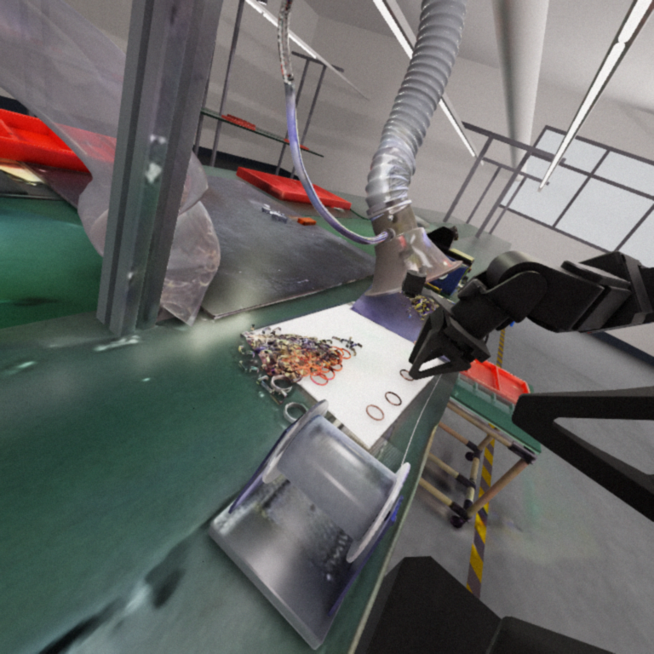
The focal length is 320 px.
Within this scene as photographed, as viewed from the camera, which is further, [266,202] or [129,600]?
[266,202]

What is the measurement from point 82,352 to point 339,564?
288 millimetres

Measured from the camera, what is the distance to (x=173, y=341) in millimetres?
358

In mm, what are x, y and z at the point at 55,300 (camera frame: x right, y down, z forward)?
(-294, -29, 345)

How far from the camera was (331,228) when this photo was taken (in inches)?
44.84

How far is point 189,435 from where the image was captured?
27.0cm

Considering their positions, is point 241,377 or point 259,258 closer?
point 241,377

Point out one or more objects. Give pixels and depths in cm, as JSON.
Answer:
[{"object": "thin flexible hose", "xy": [286, 14], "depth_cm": 35.7}, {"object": "white paper sheet", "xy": [385, 364], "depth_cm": 48.6}, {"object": "metal reel", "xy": [319, 534], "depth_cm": 23.0}]

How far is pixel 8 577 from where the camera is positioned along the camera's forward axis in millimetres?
166

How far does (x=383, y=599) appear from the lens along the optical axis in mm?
796

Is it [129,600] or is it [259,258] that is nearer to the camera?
[129,600]

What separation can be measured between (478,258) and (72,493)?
2123mm

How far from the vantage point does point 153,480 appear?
23.0 centimetres

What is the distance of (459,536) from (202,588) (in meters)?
1.415

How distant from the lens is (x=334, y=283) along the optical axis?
670mm

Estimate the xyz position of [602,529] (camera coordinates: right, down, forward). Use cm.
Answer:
(139.7, 102.6, 161.8)

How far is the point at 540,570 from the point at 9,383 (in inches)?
70.00

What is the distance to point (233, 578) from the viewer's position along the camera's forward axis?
0.200 metres
